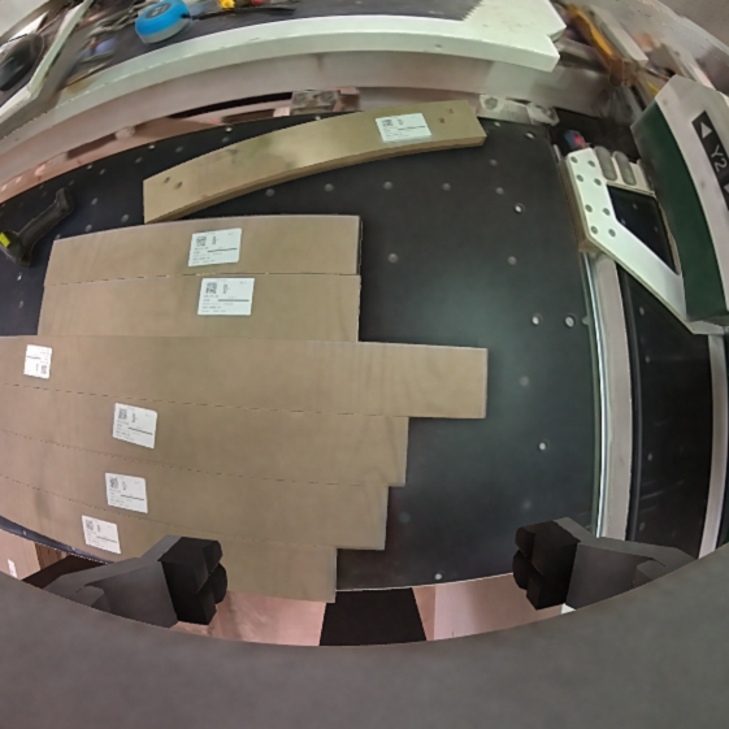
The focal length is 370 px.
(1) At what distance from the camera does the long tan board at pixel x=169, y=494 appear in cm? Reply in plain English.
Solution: In this image, the depth of the long tan board at pixel x=169, y=494 is roughly 34.5 cm.
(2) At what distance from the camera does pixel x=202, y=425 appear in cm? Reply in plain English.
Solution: In this image, the depth of pixel x=202, y=425 is roughly 35.2 cm.
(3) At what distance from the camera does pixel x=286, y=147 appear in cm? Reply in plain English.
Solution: In this image, the depth of pixel x=286, y=147 is roughly 38.1 cm.
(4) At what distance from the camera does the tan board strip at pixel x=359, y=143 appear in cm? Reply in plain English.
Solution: In this image, the depth of the tan board strip at pixel x=359, y=143 is roughly 38.2 cm.
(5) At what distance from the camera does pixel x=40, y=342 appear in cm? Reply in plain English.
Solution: In this image, the depth of pixel x=40, y=342 is roughly 35.8 cm.
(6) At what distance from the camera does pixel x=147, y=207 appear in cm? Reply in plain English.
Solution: In this image, the depth of pixel x=147, y=207 is roughly 37.4 cm.
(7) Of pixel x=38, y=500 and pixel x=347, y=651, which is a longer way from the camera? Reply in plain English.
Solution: As for pixel x=38, y=500 and pixel x=347, y=651, the farther away is pixel x=38, y=500.
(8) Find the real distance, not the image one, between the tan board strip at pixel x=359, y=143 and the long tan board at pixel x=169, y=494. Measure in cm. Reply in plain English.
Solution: The segment joining the tan board strip at pixel x=359, y=143 and the long tan board at pixel x=169, y=494 has a length of 45.9 cm.
